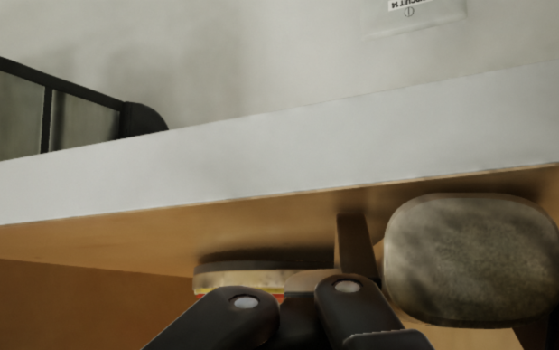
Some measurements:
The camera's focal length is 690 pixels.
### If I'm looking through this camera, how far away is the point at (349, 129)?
Estimated at 13.9 cm.

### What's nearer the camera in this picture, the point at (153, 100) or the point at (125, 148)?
The point at (125, 148) is nearer the lens.

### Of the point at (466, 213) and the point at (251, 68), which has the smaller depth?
It looks like the point at (466, 213) is nearer.

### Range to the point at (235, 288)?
Its depth is about 12.4 cm.

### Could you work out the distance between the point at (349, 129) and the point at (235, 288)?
About 3.9 cm.

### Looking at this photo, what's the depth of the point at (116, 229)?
It's about 19.5 cm away.

